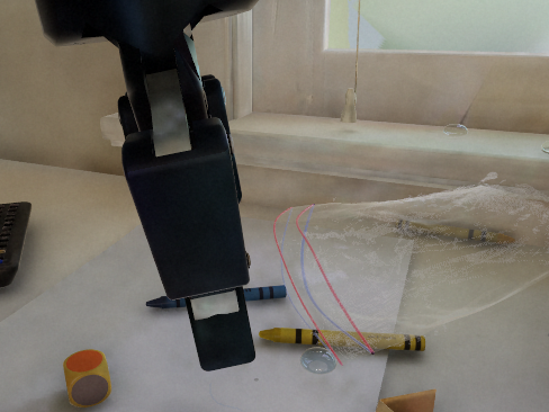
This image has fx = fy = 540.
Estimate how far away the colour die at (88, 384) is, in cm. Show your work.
Physical size ≈ 2.6 cm
Edge pixels: (82, 350), (92, 406)
Size in pixels = √((92 - 82)² + (406 - 350)²) = 57 px
Distance = focal length × physical size / size in pixels = 540 × 2.6 / 57 = 24.6 cm
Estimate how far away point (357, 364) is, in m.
0.27
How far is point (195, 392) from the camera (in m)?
0.26
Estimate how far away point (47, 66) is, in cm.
59.0
